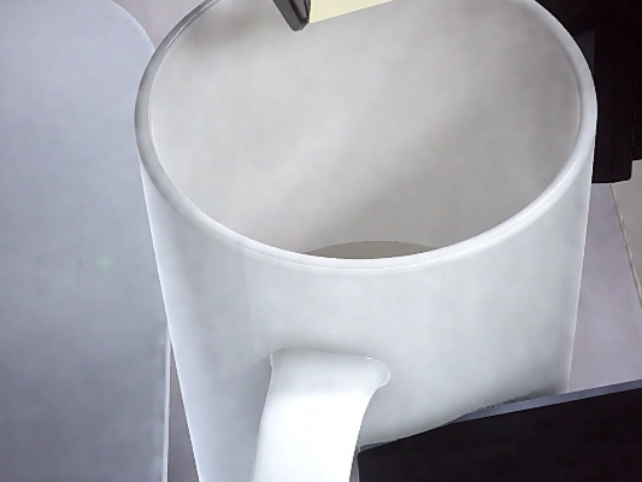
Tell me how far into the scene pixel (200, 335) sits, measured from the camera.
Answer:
Around 44.0 centimeters.
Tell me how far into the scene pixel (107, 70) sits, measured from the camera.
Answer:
Around 74.4 centimeters.
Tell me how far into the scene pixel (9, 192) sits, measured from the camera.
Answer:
Around 71.3 centimeters.
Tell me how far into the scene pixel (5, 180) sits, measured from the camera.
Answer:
Around 71.6 centimeters.
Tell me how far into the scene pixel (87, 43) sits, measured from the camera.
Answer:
Around 75.1 centimeters.
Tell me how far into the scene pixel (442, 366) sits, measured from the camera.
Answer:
Around 42.7 centimeters.
